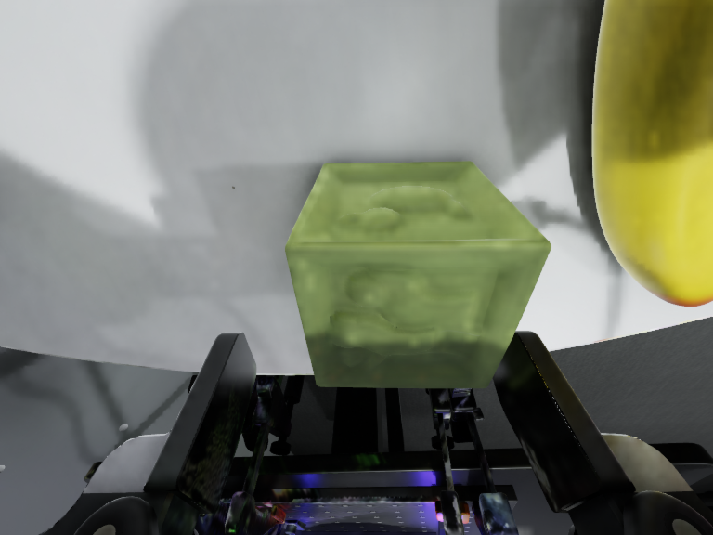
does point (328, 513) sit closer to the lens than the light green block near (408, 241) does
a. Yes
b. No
b
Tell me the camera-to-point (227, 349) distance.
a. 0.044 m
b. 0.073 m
b
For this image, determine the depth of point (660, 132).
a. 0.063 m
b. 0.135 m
a
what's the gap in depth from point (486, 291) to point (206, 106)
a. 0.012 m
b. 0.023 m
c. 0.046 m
b
